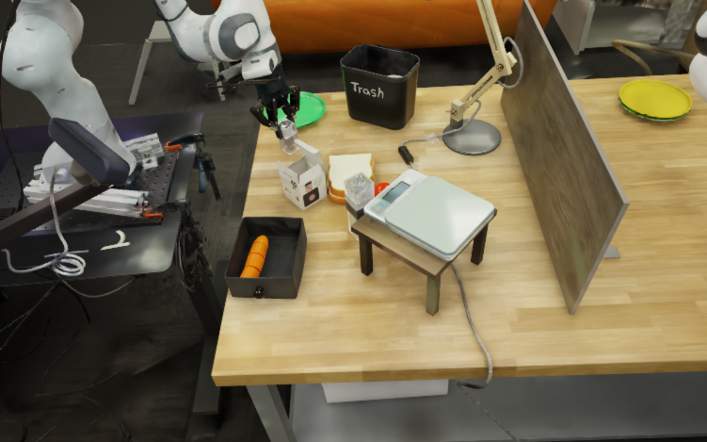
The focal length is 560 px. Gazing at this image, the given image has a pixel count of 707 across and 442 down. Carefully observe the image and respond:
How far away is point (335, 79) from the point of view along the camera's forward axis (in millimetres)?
3036

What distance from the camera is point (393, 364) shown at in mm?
998

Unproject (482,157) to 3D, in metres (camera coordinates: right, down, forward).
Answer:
(0.322, -0.157, 1.385)

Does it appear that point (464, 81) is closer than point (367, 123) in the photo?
No

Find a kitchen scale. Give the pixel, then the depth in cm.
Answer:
[419,200], 104.4 cm

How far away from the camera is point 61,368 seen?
1866 millimetres

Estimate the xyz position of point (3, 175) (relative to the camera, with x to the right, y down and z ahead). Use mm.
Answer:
(-898, -116, 1426)

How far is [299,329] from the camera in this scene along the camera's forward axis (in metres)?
1.062

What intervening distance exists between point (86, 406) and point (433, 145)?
1.353 metres

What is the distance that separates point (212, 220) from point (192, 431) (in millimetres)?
910

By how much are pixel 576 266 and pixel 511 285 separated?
0.138 metres

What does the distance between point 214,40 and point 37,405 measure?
136.0 cm

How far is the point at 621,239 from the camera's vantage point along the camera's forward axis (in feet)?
3.839

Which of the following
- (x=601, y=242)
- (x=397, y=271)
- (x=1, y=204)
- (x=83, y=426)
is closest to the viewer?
(x=601, y=242)

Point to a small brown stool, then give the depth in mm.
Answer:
(410, 250), 993 mm

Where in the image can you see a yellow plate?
(643,92)

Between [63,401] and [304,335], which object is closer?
[304,335]

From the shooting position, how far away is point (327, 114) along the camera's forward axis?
1.556 metres

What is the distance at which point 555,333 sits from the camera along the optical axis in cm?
102.2

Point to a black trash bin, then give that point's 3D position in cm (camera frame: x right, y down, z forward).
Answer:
(394, 109), at (10.6, -28.5, 142.7)

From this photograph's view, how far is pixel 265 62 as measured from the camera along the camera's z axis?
1216mm

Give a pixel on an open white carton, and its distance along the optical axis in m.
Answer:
(311, 174), 1.242 m

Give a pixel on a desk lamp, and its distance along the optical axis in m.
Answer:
(501,55), 1.224 m
